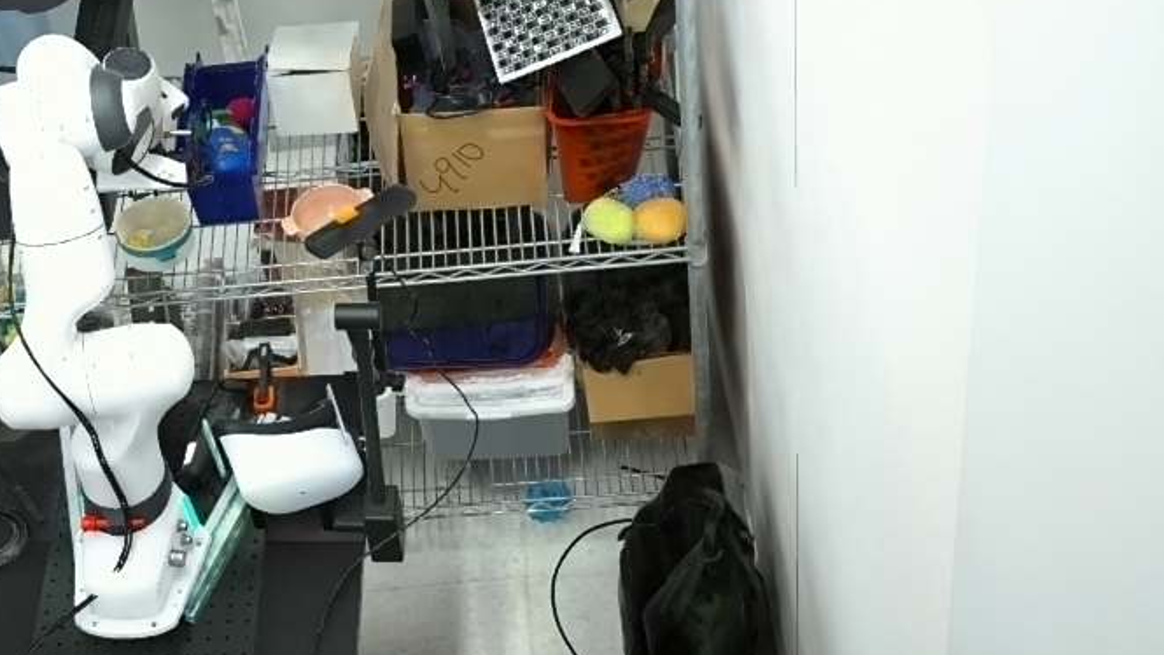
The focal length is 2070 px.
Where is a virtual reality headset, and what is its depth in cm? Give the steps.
Position in the image: (272, 464)
Endpoints: (220, 474), (351, 437)
Apparent size = √((351 − 220)² + (474 − 437)²) = 136 px
True size ≈ 18.5 cm
Distance = focal length × true size ÷ apparent size = 2070 × 18.5 ÷ 136 = 281.6 cm
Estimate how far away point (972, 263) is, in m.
1.57
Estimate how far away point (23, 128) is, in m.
2.57
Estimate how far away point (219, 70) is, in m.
3.61
